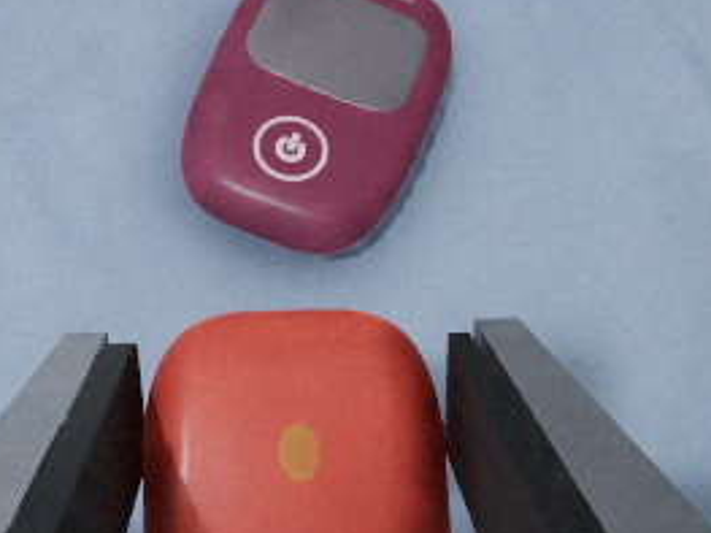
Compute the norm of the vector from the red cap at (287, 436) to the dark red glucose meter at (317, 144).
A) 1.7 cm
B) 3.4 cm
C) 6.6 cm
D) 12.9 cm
D
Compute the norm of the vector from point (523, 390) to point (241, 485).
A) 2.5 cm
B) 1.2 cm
A
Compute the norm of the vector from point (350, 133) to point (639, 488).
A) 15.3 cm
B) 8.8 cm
A
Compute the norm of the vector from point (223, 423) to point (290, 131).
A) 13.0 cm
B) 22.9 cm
A
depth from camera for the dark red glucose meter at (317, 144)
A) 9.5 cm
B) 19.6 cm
B
